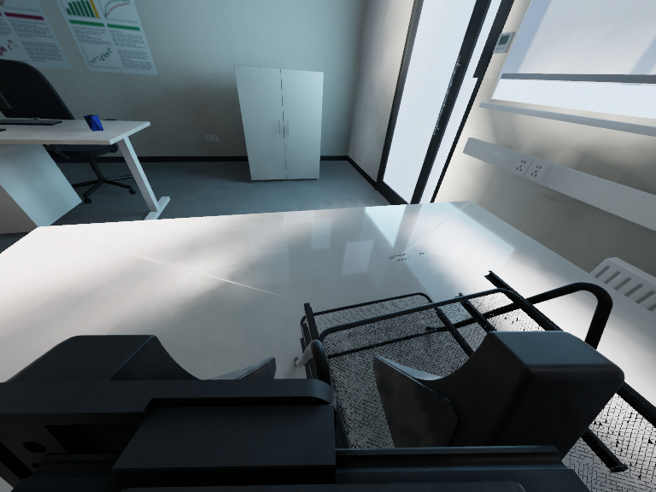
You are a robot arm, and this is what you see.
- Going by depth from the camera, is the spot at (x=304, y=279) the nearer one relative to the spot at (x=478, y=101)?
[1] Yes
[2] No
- 1
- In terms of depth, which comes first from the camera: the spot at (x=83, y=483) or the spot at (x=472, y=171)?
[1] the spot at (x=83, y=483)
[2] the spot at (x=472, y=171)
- 1
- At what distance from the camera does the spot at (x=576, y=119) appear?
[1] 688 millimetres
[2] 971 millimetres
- 2
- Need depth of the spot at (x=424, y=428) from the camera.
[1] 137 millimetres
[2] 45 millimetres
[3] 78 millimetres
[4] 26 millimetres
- 3
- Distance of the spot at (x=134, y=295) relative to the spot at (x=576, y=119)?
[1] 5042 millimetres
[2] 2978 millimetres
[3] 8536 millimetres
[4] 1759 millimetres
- 4
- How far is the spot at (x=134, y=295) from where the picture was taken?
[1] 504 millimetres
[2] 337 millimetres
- 1
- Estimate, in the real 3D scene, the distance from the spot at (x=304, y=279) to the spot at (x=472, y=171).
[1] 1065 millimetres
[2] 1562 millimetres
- 2
